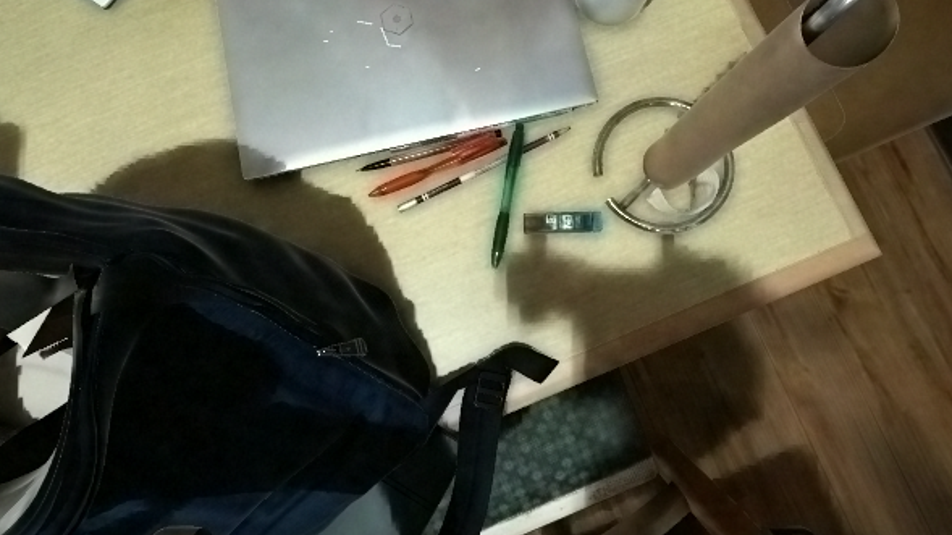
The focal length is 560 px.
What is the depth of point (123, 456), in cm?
28.8
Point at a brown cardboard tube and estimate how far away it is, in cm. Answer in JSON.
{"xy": [781, 67], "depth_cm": 27.7}
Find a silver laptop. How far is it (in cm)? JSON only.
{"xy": [497, 15], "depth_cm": 55.1}
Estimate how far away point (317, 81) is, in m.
0.542
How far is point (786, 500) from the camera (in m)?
1.207
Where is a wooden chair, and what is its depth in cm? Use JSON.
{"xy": [581, 424], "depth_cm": 79.6}
